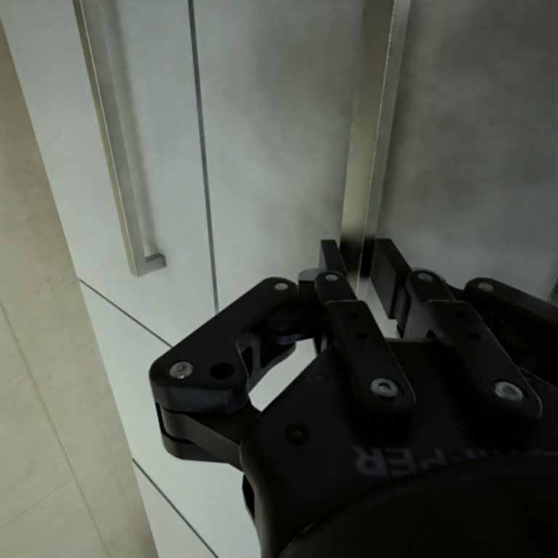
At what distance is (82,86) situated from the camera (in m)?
0.329

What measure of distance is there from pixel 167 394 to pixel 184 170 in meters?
0.228

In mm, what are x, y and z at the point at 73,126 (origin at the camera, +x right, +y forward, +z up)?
(-220, 372, 164)

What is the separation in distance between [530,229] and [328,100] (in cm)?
10.8

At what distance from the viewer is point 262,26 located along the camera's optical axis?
0.183m

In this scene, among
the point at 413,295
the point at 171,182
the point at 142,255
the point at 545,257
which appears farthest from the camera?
the point at 142,255

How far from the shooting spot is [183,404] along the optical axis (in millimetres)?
80

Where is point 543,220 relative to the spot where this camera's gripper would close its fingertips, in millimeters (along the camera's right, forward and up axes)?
(66, -35, 12)

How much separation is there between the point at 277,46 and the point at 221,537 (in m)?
0.650

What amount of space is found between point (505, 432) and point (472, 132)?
0.118 meters

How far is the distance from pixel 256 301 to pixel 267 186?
129 millimetres

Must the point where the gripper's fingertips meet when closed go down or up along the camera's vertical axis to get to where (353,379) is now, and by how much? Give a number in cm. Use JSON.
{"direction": "down", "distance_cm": 3.2}

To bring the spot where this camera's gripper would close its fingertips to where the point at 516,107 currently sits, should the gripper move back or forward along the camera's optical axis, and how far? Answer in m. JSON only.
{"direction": "back", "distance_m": 0.041}

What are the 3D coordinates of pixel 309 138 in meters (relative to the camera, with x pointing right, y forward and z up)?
(0.016, 0.189, 0.076)

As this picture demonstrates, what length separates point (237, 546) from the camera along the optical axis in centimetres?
51.5

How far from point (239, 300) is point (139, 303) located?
0.352 meters

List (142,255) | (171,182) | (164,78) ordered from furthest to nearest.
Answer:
1. (142,255)
2. (171,182)
3. (164,78)

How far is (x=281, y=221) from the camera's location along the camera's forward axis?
8.81 inches

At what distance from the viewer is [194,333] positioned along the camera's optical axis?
0.310 feet

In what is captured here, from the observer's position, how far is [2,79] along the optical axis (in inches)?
18.91

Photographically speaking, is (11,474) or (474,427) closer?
(474,427)

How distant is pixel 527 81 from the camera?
123 millimetres

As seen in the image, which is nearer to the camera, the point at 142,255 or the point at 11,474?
the point at 142,255

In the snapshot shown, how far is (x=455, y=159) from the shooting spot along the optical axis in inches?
5.75

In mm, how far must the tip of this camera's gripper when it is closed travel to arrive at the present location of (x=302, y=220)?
55

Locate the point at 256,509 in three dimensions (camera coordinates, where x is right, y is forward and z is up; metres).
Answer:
(-0.004, 0.067, -0.044)

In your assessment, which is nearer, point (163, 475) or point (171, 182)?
point (171, 182)
